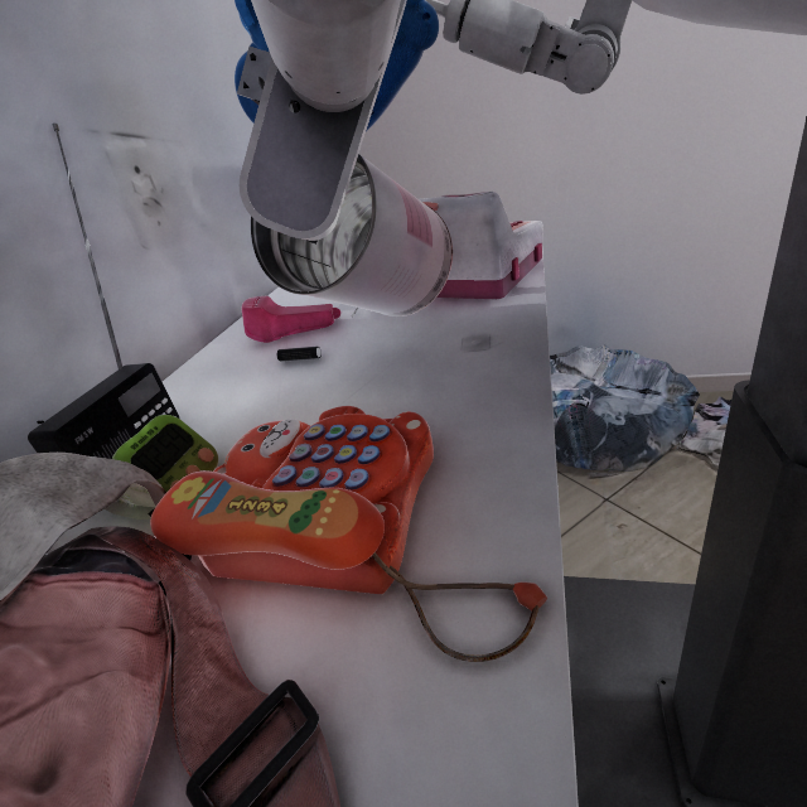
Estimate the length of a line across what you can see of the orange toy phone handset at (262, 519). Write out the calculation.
True span ≈ 12.8 cm
Opposite edges: (155, 508), (384, 532)
Span in pixels = √((384 − 155)² + (532 − 508)²) = 230 px
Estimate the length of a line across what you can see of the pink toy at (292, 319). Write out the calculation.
True span ≈ 11.2 cm
Opposite edges: (243, 319), (335, 319)
Span in pixels = 335 − 243 = 92 px
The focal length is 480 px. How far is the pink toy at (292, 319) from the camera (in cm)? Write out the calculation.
Depth = focal length × true span / span in pixels = 480 × 11.2 / 92 = 58.4 cm
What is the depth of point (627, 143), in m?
1.529
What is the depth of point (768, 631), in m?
0.459
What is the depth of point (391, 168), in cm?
172.3
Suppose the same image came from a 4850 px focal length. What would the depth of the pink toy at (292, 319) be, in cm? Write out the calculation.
Depth = focal length × true span / span in pixels = 4850 × 11.2 / 92 = 590.4 cm
